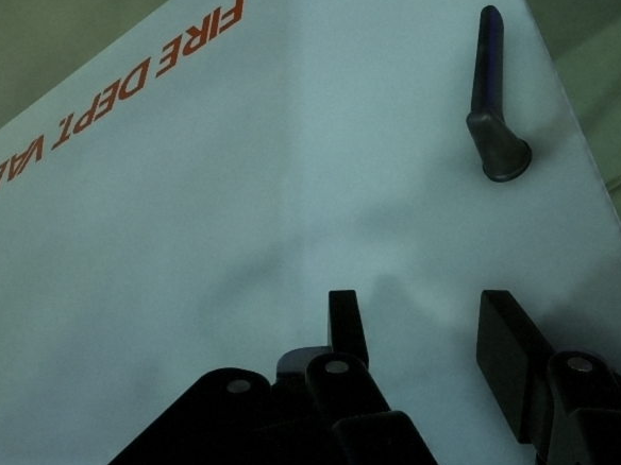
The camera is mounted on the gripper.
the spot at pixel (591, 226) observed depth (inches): 7
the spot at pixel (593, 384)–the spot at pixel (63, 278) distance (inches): 12
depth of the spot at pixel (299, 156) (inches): 11
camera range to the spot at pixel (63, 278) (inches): 14
